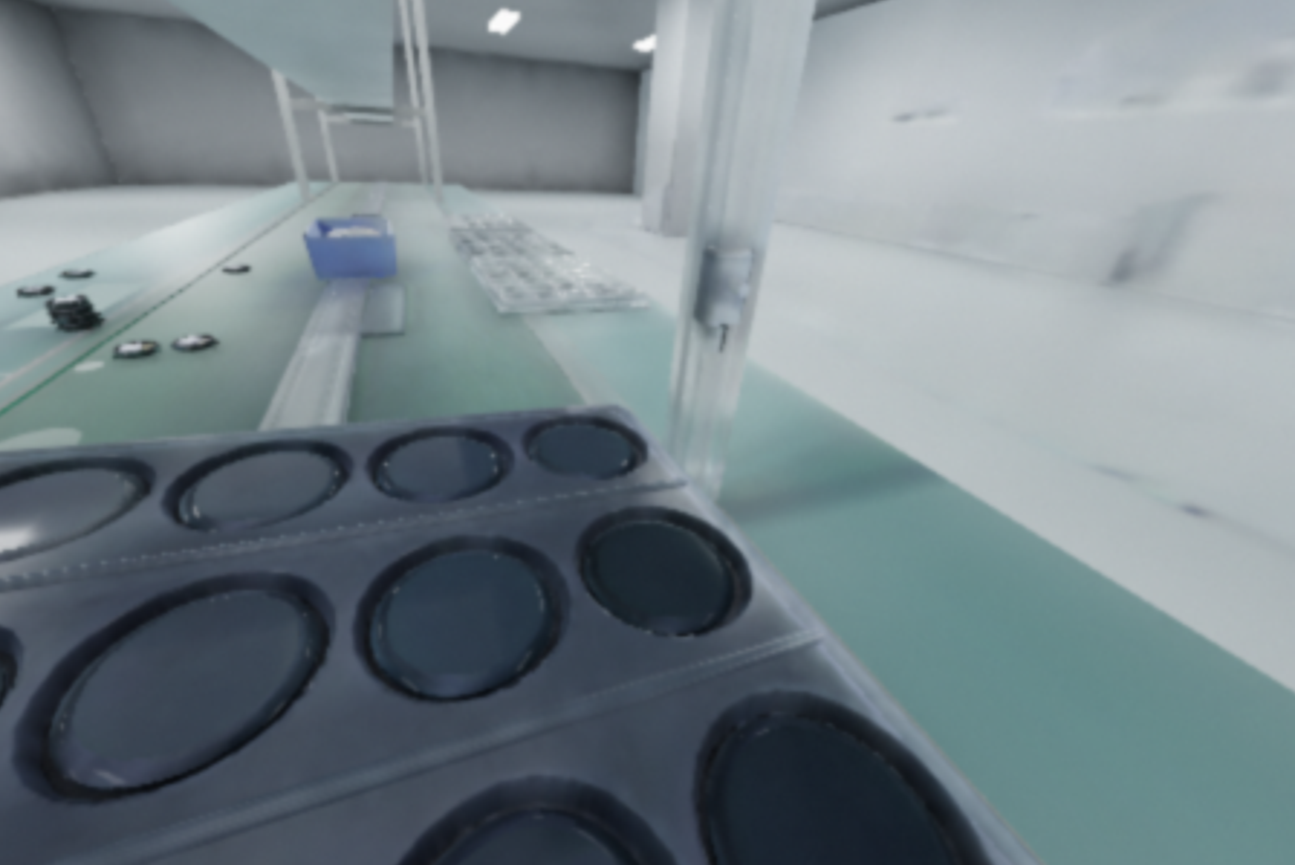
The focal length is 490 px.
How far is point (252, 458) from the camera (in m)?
0.17
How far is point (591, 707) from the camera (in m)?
0.10
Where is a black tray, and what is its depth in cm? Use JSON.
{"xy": [397, 788], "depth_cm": 8.5}
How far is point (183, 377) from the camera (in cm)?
56.0
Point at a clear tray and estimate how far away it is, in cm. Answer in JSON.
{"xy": [510, 282], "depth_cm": 93.2}
